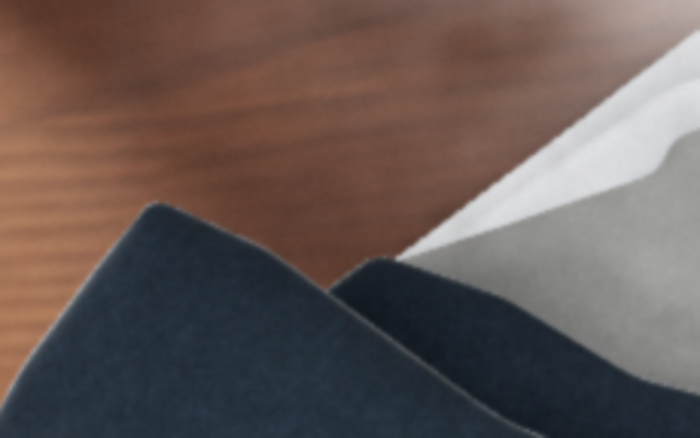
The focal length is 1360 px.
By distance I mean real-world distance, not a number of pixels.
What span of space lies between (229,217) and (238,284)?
0.09 m

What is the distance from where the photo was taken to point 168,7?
37.3 cm

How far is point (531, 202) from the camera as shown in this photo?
0.30 m

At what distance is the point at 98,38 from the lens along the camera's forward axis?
37.8cm

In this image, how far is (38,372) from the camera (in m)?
0.27

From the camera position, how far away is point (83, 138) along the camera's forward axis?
372mm

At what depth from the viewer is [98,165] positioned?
1.206 feet

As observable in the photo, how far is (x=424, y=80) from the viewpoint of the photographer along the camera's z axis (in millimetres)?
340

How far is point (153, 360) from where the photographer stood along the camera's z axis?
261mm

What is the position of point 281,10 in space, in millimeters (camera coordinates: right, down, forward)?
(-18, -55, 360)

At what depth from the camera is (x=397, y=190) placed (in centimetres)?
33.6

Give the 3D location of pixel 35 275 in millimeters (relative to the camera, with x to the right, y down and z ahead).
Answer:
(-82, 15, 366)

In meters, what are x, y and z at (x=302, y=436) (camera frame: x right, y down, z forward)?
(-0.008, 0.038, 0.239)

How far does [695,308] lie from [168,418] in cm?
10.1

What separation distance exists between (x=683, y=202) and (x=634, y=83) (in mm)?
53

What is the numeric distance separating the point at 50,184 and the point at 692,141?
0.18m
